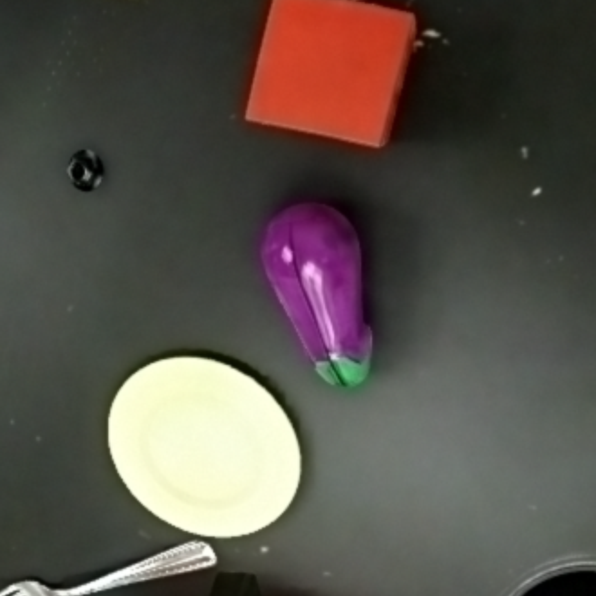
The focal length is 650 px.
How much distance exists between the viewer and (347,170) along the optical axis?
25.5 cm

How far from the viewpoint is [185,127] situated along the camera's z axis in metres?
0.262

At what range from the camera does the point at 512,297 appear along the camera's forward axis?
257 mm

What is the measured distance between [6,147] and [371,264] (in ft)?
0.581

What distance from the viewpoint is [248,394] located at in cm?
28.5

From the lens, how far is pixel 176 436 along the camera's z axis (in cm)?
30.1

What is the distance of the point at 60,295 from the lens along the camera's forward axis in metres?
0.295

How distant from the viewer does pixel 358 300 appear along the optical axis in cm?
24.5

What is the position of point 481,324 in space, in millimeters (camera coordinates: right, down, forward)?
(76, 11, 263)

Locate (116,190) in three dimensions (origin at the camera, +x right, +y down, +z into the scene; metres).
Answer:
(-0.080, -0.047, 0.275)

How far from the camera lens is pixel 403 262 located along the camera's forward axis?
0.262 meters

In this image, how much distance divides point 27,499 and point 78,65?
22.7cm

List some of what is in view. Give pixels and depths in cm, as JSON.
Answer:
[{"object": "red block", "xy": [365, 58], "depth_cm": 20.0}, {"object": "cream round disc", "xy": [201, 483], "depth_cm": 30.6}, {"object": "purple eggplant toy", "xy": [335, 336], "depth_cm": 24.4}]
